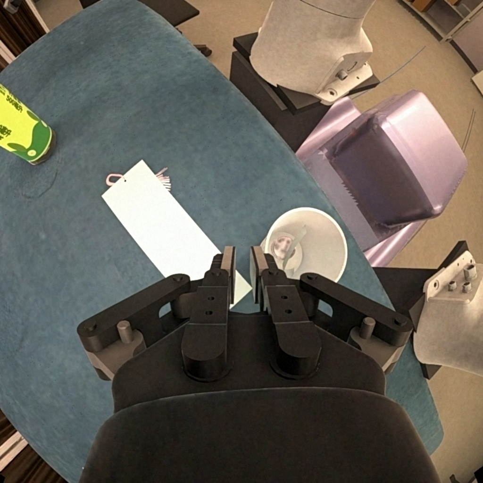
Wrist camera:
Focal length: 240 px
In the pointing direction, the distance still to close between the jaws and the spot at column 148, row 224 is 12.2 cm.
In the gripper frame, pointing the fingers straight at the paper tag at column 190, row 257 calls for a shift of 5.8 cm left and 4.3 cm down.
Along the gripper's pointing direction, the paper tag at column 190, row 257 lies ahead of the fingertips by 11.2 cm.
